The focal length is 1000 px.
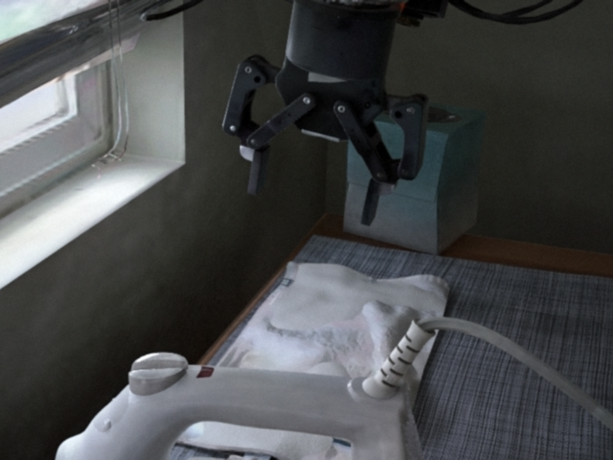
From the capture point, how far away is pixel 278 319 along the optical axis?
0.856 metres

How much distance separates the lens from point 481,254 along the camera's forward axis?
1023 millimetres

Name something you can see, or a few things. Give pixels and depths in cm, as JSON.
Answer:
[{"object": "white clothes iron", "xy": [335, 405], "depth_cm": 52.2}]

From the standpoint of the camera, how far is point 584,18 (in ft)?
3.932

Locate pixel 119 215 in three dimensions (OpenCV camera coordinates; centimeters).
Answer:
(-15.2, -1.2, 81.0)

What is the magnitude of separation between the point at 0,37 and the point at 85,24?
0.085 metres

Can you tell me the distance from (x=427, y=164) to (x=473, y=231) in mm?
369

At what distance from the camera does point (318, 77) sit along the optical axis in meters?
0.718

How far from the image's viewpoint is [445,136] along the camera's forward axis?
975mm

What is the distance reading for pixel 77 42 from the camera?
74.7 cm

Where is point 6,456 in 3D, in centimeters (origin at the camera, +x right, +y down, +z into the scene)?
(-21.2, 16.0, 70.1)

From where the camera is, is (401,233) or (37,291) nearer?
(37,291)

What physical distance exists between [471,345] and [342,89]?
26.1 cm

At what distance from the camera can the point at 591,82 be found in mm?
1222

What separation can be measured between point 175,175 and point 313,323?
187 millimetres

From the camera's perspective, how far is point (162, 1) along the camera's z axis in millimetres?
742

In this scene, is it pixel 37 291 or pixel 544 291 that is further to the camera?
pixel 544 291

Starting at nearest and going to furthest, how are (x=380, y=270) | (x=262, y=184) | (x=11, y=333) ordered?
(x=11, y=333) → (x=262, y=184) → (x=380, y=270)
